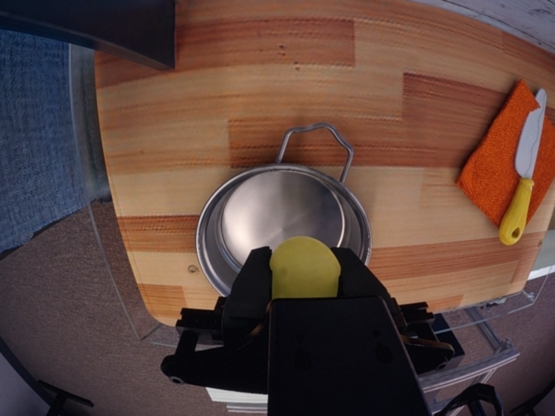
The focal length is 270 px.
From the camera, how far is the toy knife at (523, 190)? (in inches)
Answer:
approximately 5.7 inches
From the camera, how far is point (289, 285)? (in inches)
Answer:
approximately 4.1 inches
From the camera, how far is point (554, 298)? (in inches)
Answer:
approximately 38.5 inches
